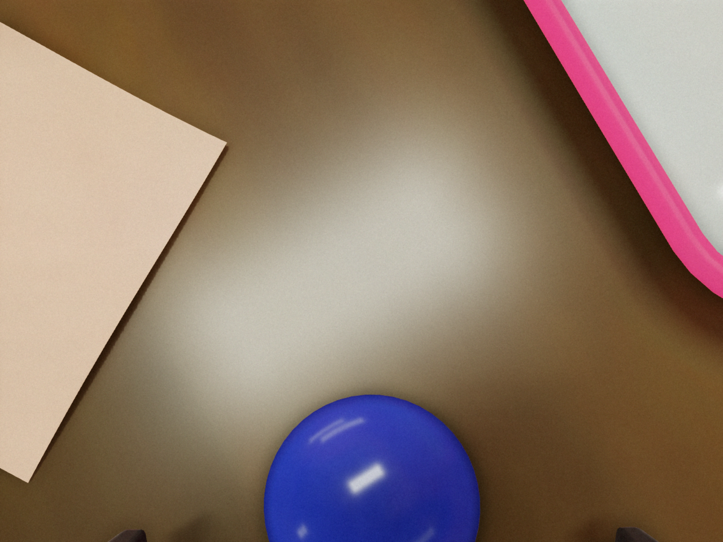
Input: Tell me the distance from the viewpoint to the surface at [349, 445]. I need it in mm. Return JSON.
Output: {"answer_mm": 125}
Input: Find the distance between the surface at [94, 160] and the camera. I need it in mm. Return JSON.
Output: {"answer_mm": 140}
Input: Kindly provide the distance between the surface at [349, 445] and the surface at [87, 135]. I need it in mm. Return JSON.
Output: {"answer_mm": 81}
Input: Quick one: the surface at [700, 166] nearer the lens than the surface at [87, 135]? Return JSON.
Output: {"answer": true}
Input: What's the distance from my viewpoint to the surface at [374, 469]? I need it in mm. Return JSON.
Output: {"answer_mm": 123}
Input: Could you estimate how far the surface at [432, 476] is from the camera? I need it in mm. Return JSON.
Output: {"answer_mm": 124}
